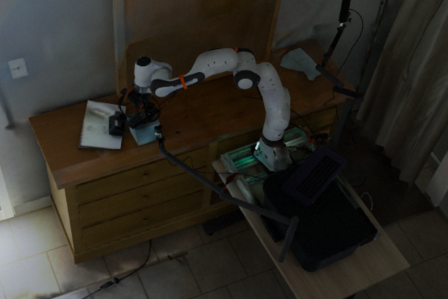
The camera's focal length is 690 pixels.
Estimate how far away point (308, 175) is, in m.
3.452
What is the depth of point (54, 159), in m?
3.531
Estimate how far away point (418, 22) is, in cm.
399.7
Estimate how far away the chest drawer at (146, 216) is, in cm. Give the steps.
True size ≈ 75.1 cm
Edges: (82, 237), (202, 198)
Apparent size = √((202 - 82)² + (237 - 198)²) = 126 px
Distance = focal length · true size / apparent size = 690 · 75.1 / 126 = 411.3 cm
